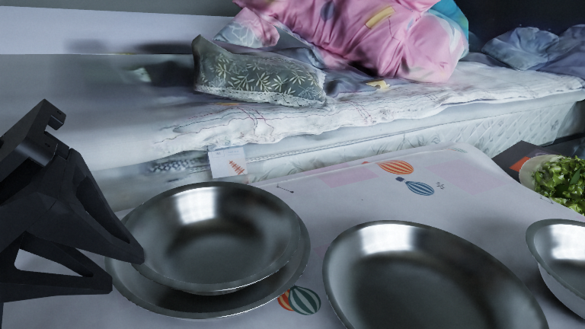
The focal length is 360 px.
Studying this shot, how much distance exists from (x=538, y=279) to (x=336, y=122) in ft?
1.214

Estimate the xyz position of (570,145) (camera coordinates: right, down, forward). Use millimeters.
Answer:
(1099, -74, 1405)

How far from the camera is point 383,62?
0.912m

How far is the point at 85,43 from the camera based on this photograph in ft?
3.202

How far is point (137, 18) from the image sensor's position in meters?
1.517

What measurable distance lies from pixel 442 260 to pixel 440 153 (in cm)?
32.9

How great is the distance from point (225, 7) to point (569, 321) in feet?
6.655

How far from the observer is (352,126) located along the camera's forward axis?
67.9cm

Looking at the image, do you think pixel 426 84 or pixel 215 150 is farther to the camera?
pixel 426 84

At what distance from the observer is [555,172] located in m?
0.604

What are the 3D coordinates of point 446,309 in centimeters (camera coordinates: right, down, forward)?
(14.3, 13.5, 33.1)

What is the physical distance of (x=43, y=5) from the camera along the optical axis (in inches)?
62.08

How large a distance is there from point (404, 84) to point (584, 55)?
2.599ft

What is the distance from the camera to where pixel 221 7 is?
1.961 meters

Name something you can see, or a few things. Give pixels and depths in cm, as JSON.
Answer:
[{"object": "steel bowl", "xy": [208, 250], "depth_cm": 36.5}, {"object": "pillow", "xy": [224, 68], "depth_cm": 65.5}, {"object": "mattress tag", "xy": [234, 157], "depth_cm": 53.3}]

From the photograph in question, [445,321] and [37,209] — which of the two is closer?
[37,209]

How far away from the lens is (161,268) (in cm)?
32.9

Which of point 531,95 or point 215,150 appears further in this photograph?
point 531,95
